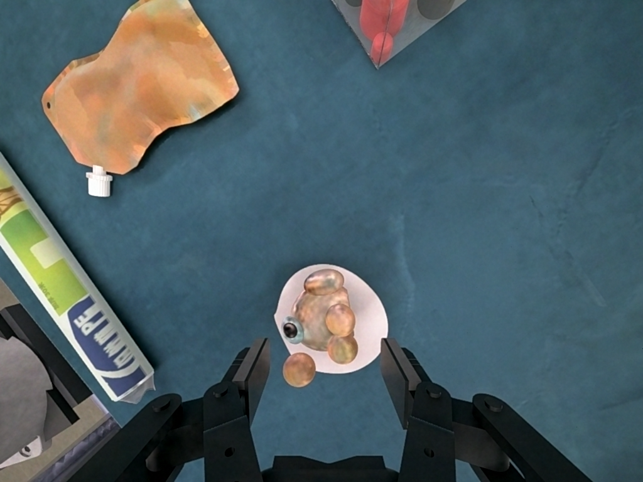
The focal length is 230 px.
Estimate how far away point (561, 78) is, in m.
0.187
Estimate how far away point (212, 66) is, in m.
0.191
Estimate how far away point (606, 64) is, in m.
0.183
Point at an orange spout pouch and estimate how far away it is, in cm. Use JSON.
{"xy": [153, 54], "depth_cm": 17.4}
